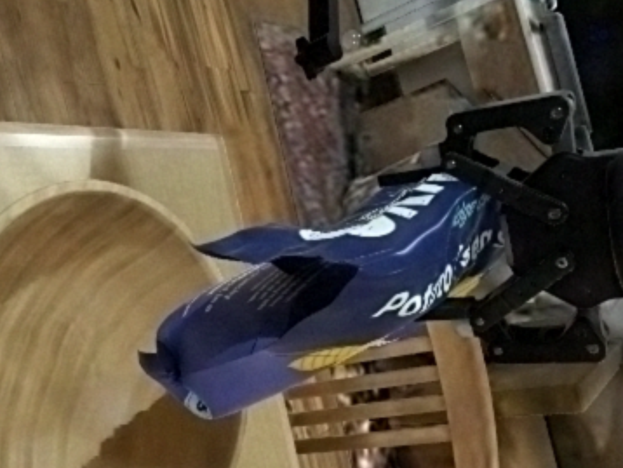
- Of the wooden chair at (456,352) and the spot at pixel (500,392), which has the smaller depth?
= wooden chair at (456,352)
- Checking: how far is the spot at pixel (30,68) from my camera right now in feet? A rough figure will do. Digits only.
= 5
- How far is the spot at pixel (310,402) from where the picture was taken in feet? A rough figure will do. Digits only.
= 7
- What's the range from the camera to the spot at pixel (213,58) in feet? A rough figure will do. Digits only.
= 7
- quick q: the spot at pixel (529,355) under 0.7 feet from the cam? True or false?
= false
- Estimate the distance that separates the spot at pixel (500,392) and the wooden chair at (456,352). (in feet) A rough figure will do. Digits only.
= 4
